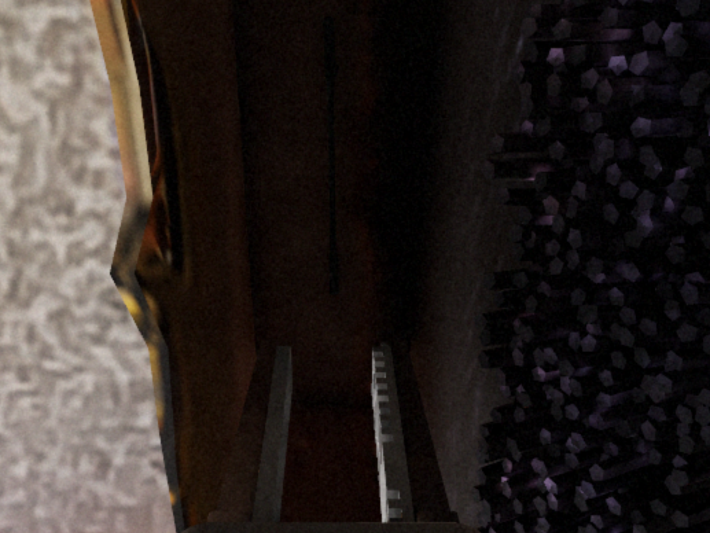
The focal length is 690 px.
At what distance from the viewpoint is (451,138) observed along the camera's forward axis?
0.230 meters

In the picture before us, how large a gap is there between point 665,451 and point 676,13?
72mm

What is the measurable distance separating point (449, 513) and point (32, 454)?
0.321 meters

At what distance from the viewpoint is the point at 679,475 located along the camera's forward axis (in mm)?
115

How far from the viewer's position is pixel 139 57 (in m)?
0.134

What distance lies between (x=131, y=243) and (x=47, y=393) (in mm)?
247

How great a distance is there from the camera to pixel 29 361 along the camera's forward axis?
332 mm

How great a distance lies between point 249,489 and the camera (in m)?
0.109

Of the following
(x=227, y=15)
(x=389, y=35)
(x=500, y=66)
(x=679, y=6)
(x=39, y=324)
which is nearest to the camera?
(x=679, y=6)

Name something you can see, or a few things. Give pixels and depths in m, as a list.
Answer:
- black rod (328, 69): 0.271 m

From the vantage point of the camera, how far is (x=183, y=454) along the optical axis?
0.162 meters

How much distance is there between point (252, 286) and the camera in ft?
1.024

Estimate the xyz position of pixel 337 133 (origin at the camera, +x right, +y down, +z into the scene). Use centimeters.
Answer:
(-0.7, -5.4, 28.5)

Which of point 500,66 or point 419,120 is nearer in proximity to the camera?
point 500,66

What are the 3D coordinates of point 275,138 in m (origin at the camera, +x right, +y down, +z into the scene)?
(-0.033, -0.052, 0.285)

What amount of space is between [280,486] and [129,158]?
0.216 feet

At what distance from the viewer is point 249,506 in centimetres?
10.6

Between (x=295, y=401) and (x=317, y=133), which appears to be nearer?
(x=317, y=133)
